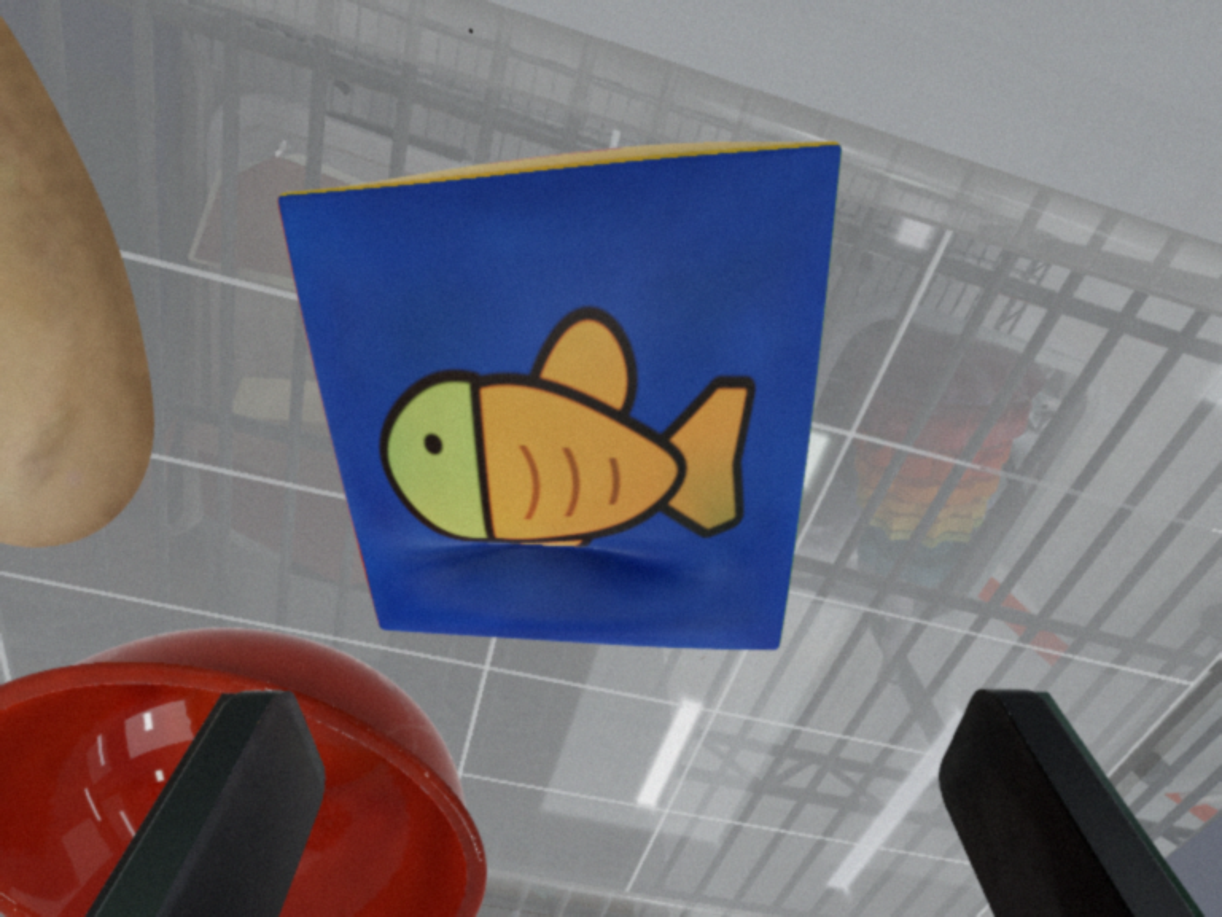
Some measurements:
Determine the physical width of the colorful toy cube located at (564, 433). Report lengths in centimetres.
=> 7.6 centimeters.
